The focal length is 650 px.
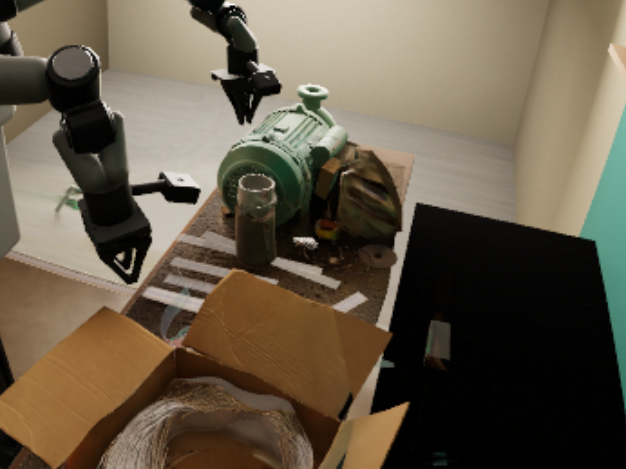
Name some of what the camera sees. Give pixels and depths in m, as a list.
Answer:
- white wire coil (275,422): 0.952 m
- big cardboard box (82,377): 0.920 m
- camouflage bag (362,201): 1.446 m
- cylindrical container (261,210): 1.278 m

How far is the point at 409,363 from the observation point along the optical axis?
1.437m

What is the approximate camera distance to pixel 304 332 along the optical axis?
0.995 m

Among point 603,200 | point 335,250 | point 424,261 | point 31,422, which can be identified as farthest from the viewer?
point 603,200

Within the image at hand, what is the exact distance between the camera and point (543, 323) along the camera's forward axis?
1577 millimetres

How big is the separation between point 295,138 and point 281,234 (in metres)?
0.214

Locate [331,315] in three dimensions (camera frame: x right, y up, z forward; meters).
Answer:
(0.029, -0.125, 0.998)

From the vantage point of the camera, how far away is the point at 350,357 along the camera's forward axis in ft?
3.160

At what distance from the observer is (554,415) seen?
52.38 inches

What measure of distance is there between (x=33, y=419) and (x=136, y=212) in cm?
35.6

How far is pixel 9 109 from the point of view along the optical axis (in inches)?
42.73

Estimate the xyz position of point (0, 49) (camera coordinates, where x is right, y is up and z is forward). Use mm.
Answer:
(-580, 332, 1081)

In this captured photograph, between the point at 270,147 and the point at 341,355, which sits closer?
the point at 341,355

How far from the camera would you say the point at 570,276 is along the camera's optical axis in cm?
174.6

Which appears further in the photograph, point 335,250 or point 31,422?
point 335,250

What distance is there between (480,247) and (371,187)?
0.513 meters

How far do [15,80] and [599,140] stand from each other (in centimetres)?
192.3

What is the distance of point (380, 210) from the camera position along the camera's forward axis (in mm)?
1473
